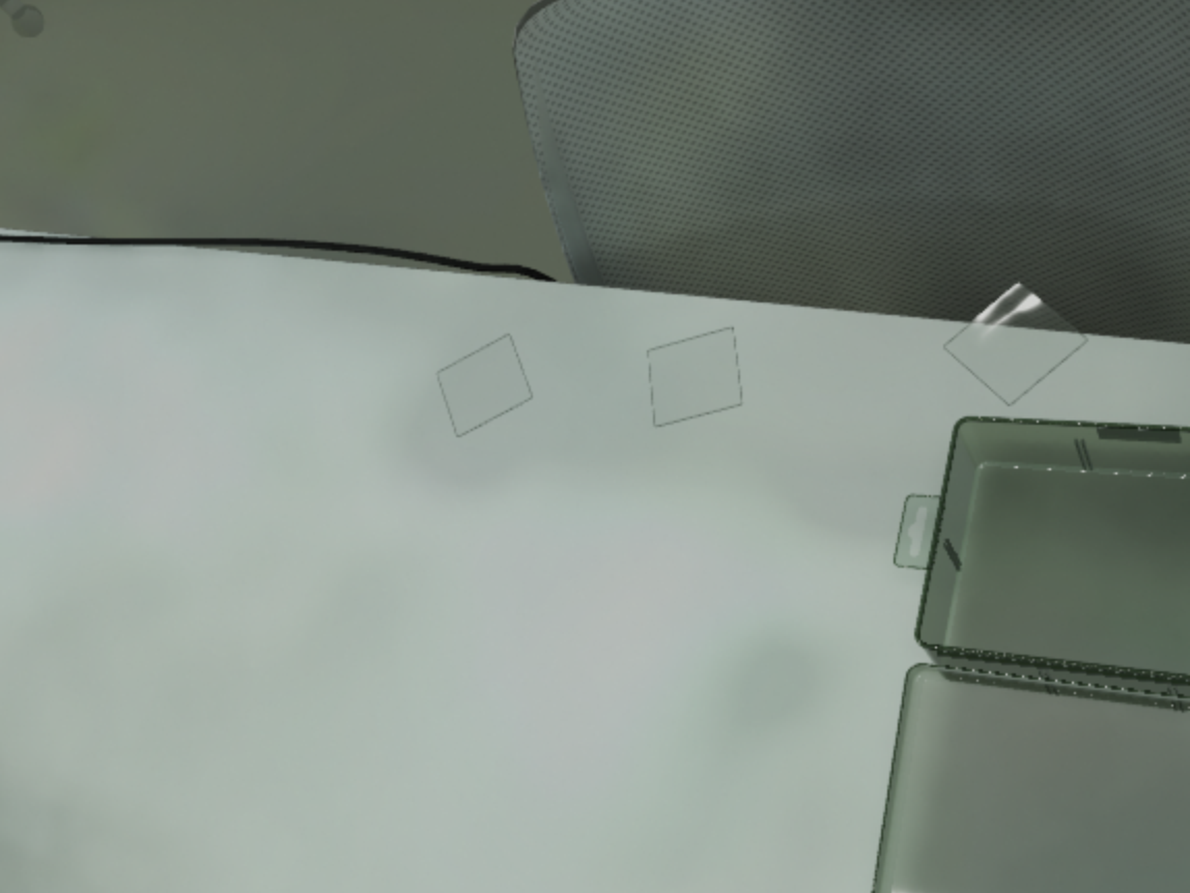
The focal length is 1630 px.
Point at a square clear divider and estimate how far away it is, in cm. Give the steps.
Position in the image: (1027, 334)
Edges: (975, 376), (1054, 310)
Apparent size = sqrt((1054 - 975)^2 + (376 - 310)^2) = 103 px
True size ≈ 5.1 cm
Depth = focal length * true size / apparent size = 1630 * 5.1 / 103 = 80.7 cm
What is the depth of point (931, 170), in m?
0.922
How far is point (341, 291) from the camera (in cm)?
103.8
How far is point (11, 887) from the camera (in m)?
0.930
